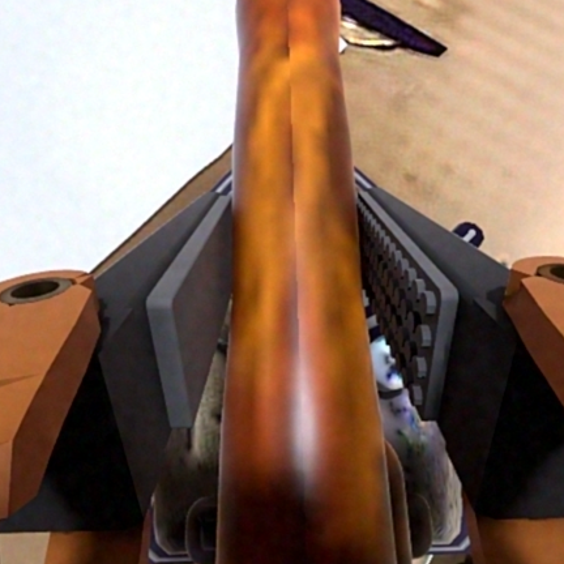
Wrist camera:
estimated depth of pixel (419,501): 5 inches.
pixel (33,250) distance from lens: 9 inches.
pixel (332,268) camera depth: 3 inches.
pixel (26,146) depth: 9 inches.
